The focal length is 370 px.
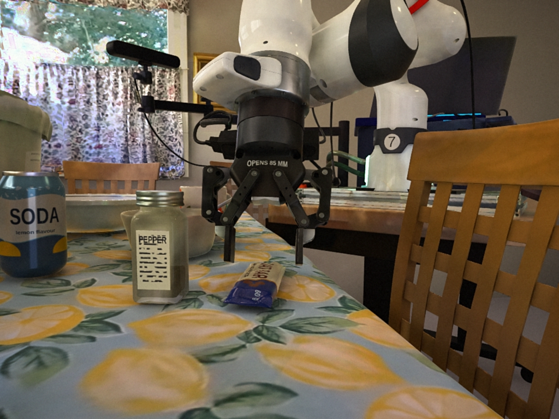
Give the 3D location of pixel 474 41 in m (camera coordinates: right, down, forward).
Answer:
(0.557, -0.481, 1.062)

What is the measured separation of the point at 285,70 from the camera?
0.391m

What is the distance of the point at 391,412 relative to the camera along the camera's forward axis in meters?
0.185

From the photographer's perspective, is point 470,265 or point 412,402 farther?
point 470,265

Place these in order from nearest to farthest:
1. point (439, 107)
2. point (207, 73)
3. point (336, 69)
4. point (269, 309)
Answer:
1. point (269, 309)
2. point (207, 73)
3. point (336, 69)
4. point (439, 107)

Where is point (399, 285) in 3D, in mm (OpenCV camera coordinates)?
(206, 130, 637)

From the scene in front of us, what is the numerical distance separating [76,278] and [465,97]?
1.092 meters

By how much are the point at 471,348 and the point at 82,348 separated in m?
0.464

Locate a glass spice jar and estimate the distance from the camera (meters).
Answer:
(159, 238), 0.325 meters

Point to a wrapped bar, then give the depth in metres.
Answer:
(259,294), 0.332 metres

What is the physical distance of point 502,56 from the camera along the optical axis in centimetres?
105.2

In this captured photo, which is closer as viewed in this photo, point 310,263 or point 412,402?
point 412,402

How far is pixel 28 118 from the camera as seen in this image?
48.6cm

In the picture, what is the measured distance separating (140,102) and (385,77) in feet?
2.253

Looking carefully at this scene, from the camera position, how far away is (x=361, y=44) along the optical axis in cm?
41.0

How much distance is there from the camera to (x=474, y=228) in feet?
1.724

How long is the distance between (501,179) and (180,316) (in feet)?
1.455

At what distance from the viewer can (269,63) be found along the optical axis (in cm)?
38.3

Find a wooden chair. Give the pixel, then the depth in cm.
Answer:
(463, 158), 57.1 cm

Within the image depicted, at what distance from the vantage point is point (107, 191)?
1.760 metres
